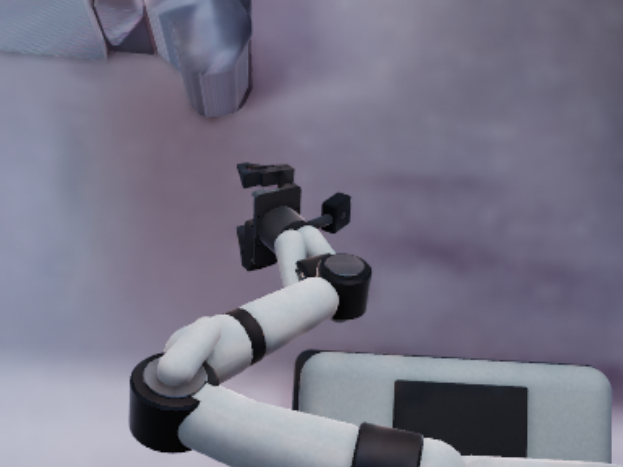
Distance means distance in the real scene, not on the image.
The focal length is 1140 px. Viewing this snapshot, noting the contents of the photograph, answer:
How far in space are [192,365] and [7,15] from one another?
0.869m

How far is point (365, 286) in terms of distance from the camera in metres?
1.320

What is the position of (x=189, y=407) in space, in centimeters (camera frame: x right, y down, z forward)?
(-11.8, 16.8, 110.0)

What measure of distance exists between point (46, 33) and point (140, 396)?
35.83 inches

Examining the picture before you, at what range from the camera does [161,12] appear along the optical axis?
171.5 centimetres

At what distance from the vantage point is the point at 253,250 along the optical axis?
1.457m

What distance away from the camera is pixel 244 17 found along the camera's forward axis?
165.8 centimetres

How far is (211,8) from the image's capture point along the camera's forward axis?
5.427ft

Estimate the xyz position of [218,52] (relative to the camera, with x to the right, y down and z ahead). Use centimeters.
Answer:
(-13.5, -26.2, 165.4)

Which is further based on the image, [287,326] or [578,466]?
[287,326]

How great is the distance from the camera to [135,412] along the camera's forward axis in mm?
1120

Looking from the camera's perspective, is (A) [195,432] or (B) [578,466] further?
(B) [578,466]

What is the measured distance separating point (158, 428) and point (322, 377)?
2.019 ft

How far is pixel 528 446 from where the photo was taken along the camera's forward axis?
1.702m

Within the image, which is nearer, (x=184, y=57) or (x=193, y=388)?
(x=193, y=388)

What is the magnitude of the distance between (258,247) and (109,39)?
24.41 inches

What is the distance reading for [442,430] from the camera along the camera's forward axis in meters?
1.692
